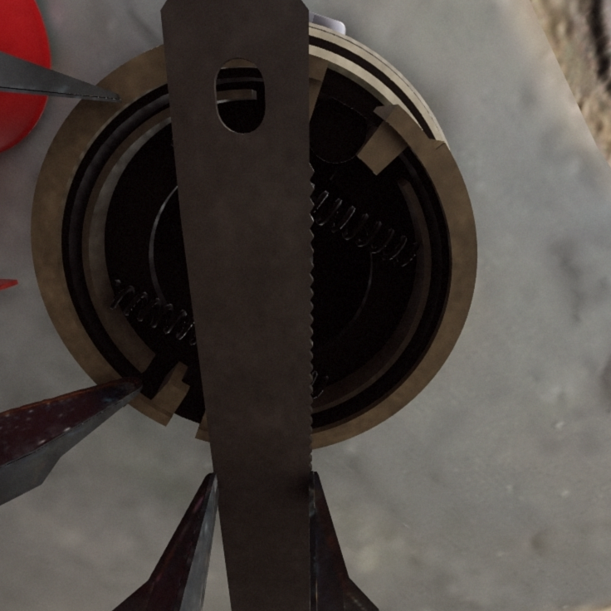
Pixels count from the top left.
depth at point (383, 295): 5 in
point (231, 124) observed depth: 5 in
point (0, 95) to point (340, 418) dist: 6 in
